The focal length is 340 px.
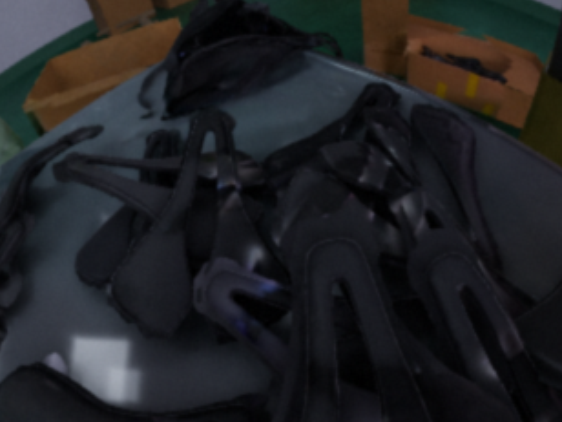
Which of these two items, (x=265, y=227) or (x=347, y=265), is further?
(x=265, y=227)

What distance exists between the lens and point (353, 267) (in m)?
0.16

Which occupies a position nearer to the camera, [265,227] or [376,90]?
[265,227]

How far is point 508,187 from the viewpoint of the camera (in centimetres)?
31.8

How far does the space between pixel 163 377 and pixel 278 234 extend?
15.4 centimetres

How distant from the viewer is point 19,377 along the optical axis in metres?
0.20

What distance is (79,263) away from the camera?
0.979 feet

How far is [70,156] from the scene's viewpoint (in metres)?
0.33

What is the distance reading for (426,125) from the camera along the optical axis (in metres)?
0.37

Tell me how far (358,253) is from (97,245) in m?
0.27

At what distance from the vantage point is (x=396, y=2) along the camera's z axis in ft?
4.84

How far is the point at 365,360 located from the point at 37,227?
41.1cm

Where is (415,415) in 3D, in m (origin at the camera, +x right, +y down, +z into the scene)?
(0.059, 0.088, 0.120)

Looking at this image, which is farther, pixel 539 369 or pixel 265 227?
pixel 265 227

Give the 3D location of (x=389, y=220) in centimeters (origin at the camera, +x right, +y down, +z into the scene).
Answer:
(10.0, 0.9, 30.0)

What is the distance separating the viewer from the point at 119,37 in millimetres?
1579

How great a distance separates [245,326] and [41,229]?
32.3 centimetres

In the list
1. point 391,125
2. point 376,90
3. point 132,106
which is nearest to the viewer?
point 391,125

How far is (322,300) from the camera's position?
160 millimetres

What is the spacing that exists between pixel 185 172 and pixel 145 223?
0.216ft

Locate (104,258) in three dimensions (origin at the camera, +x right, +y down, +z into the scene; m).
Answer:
(-0.168, 0.048, 0.293)

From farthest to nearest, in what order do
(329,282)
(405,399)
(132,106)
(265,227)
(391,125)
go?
1. (132,106)
2. (391,125)
3. (265,227)
4. (329,282)
5. (405,399)

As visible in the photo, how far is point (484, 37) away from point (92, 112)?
2362mm
